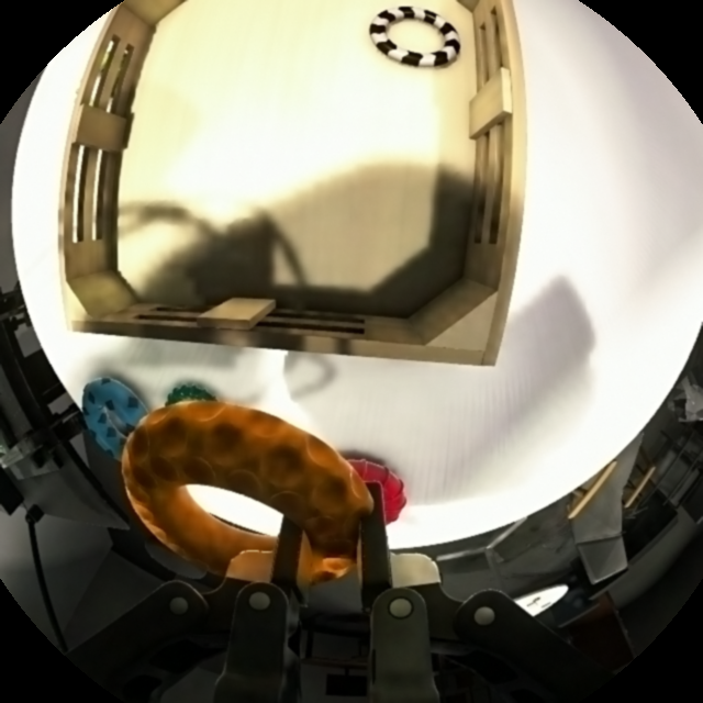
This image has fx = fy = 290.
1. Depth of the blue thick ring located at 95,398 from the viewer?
Approximately 183 mm
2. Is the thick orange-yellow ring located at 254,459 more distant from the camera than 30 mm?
Yes
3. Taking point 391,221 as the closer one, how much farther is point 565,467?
Approximately 81 mm
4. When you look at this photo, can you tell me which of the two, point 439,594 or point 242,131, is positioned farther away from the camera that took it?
Point 242,131
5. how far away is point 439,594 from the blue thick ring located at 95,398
Approximately 284 mm
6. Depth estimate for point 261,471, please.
Approximately 58 mm
